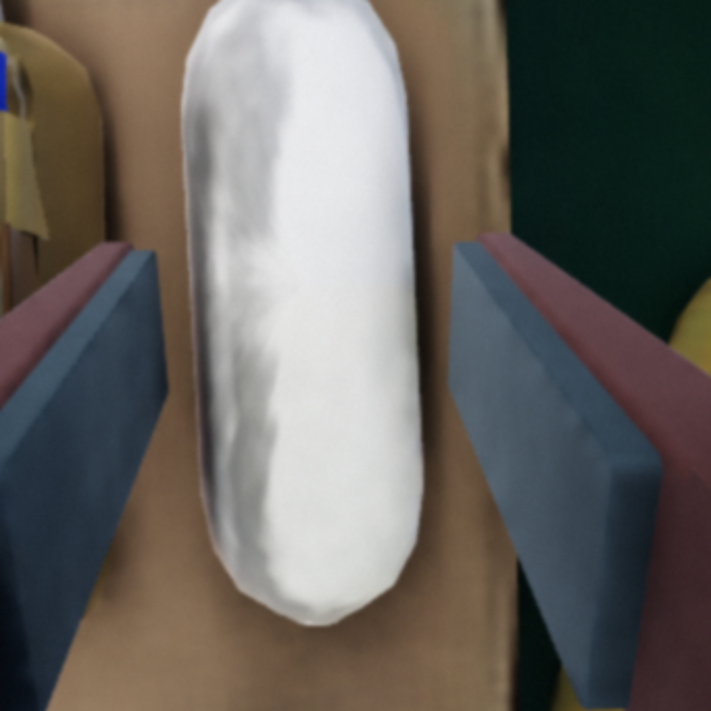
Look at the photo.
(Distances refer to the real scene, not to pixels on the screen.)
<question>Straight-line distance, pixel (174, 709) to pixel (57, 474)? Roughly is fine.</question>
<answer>9 centimetres</answer>
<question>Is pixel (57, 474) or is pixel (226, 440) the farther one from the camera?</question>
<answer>pixel (226, 440)</answer>
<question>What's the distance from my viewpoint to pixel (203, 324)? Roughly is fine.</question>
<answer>11 centimetres</answer>
